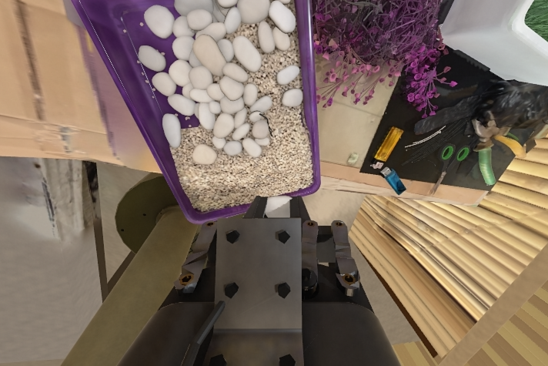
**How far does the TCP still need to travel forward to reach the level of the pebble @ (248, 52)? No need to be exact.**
The pebble @ (248, 52): 9 cm.

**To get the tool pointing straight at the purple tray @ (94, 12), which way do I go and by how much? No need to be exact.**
18 cm to the left and 19 cm up, roughly.

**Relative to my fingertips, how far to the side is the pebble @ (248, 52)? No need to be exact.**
That's 4 cm to the left.

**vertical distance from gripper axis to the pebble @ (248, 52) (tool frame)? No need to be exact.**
A correction of 16 cm up.

